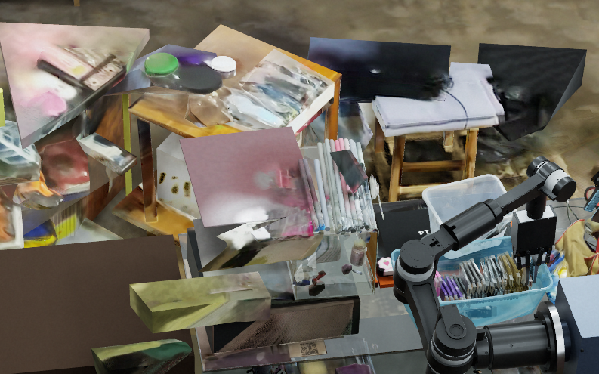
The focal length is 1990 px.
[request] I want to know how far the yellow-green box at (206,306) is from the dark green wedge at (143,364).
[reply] 0.19 m
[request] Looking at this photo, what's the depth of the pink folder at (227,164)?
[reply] 4.59 m
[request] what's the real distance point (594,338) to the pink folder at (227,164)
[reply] 1.02 m
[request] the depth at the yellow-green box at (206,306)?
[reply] 4.42 m
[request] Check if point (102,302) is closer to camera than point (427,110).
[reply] Yep
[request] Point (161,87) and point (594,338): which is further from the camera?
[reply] Point (161,87)
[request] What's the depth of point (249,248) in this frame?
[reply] 4.40 m
